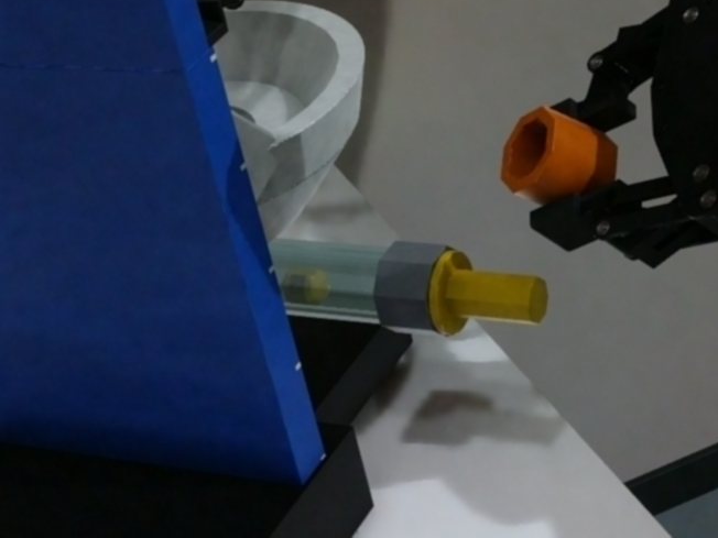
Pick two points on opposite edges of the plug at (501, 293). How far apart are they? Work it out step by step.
Physical size ≈ 3.9 cm
Endpoints: (429, 293), (548, 293)
Size in the image = 548 - 429 = 119 px
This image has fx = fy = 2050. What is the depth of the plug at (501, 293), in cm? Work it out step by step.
Distance from the camera = focal length · physical size / size in the image = 2050 · 3.9 / 119 = 67.2 cm
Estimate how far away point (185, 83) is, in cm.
57.6
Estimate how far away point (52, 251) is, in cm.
63.8
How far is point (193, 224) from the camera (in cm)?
60.5
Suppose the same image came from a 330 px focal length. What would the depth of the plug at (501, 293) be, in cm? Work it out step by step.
Distance from the camera = focal length · physical size / size in the image = 330 · 3.9 / 119 = 10.8 cm
